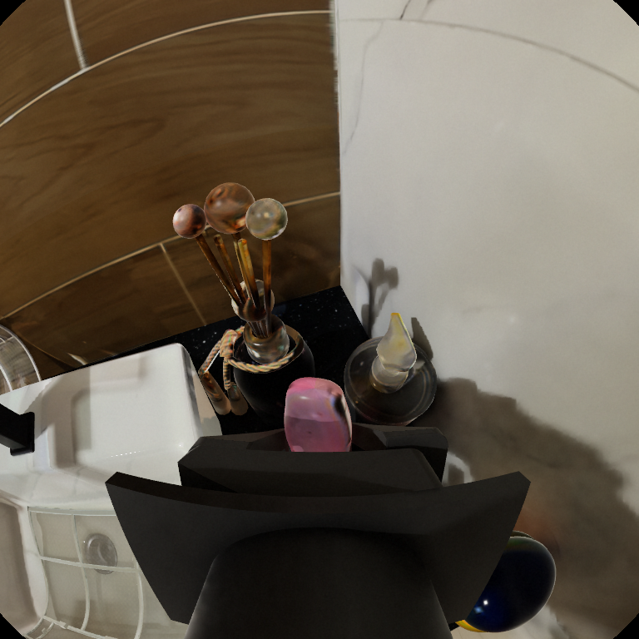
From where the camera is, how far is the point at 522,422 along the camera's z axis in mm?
143

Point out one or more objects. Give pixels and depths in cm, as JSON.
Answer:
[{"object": "black tap", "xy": [22, 441], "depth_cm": 16.9}, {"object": "reed diffuser bottle", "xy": [231, 209], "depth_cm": 12.0}]

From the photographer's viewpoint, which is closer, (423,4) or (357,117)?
(423,4)

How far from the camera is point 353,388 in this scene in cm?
23.2

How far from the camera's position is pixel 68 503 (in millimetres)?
219

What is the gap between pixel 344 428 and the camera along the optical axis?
121mm

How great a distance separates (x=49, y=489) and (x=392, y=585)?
0.37 m

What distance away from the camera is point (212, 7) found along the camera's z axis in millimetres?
129

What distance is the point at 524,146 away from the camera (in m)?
0.09

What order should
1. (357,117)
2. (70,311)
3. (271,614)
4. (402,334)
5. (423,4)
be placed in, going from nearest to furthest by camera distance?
(271,614), (423,4), (402,334), (357,117), (70,311)

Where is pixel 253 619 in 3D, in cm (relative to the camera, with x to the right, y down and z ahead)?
(-1.0, 4.7, 2.9)

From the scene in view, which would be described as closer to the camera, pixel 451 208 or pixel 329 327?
pixel 451 208

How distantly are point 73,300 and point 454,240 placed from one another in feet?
1.36

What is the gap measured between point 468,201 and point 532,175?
0.157 feet

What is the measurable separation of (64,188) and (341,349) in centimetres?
37.7

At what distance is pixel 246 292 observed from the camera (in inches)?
7.35

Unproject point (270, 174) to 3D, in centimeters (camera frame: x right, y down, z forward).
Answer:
(-5.0, -14.8, 27.8)

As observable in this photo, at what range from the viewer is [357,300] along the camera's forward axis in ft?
1.32
